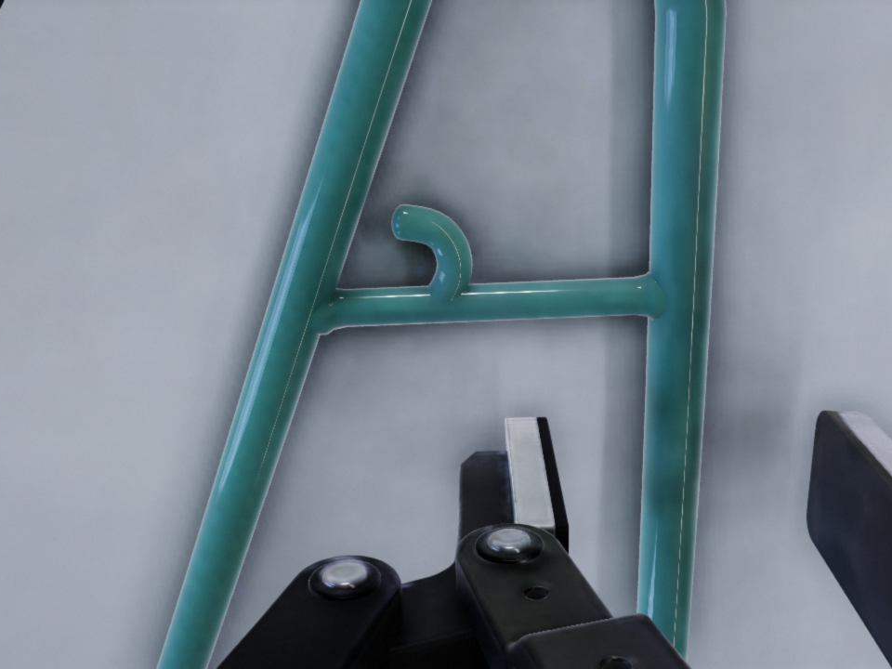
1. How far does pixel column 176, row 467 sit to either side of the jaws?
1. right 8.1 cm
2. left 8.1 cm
2
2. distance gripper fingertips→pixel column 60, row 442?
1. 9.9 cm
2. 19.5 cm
1
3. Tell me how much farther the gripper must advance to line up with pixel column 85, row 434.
0.5 cm
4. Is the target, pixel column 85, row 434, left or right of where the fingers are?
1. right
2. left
2
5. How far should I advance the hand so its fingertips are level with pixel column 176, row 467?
0.6 cm
